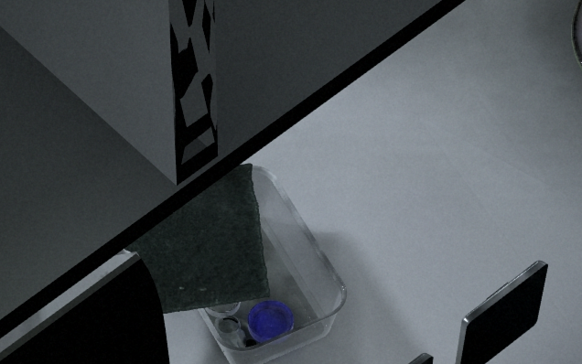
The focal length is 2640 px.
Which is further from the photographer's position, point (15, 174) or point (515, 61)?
point (515, 61)

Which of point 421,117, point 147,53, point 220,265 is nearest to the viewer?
point 147,53

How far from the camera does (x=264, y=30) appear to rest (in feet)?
5.263

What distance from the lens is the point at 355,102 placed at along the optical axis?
2.424 m

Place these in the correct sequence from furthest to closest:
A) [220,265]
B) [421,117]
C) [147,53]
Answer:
[421,117] > [220,265] > [147,53]

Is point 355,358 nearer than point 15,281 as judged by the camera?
No

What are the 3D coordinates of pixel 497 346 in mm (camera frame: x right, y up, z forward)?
(161, -128, 2059)

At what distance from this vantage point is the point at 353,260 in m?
2.321

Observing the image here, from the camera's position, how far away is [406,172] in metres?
2.378

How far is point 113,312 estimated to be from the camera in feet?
5.140

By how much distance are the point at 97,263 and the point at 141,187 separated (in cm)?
5.3

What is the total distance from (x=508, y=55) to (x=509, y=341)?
458mm

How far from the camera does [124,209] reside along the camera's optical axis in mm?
1524

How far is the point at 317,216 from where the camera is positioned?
7.704 feet

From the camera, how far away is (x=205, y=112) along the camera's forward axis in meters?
1.519

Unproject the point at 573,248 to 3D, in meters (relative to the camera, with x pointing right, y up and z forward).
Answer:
(0.249, -0.059, 2.330)

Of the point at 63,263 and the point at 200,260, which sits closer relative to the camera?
the point at 63,263

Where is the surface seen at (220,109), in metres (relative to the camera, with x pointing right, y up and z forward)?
(-0.042, 0.043, 1.568)

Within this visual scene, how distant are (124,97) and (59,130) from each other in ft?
0.211

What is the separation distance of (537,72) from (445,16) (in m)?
0.107

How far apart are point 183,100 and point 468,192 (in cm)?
86.3

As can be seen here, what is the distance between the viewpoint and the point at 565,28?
247.7 cm

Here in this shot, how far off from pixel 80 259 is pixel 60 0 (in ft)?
0.486
